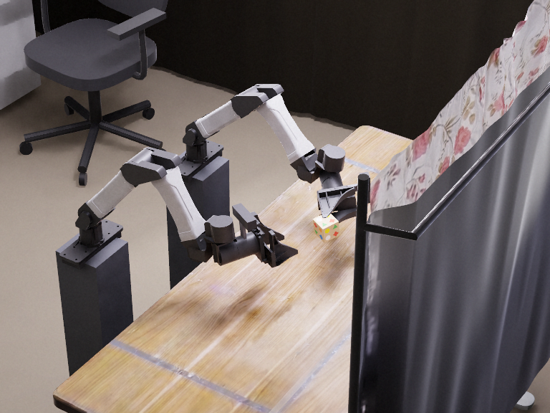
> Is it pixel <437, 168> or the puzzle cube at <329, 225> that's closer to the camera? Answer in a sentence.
Measured from the camera, the closer of pixel <437, 168> and the puzzle cube at <329, 225> is pixel <437, 168>.
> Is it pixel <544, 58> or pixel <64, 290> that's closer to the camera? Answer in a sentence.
Measured from the camera, the closer of pixel <544, 58> and pixel <64, 290> is pixel <544, 58>.
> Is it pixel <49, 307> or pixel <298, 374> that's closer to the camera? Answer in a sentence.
Measured from the camera, the closer of pixel <49, 307> and pixel <298, 374> is pixel <298, 374>.
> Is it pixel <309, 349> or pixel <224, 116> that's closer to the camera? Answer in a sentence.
Measured from the camera, the closer of pixel <309, 349> and pixel <224, 116> is pixel <309, 349>.
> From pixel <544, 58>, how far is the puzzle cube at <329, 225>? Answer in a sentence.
As the crow flies, pixel <544, 58> to the puzzle cube at <329, 225> is 2.3ft.
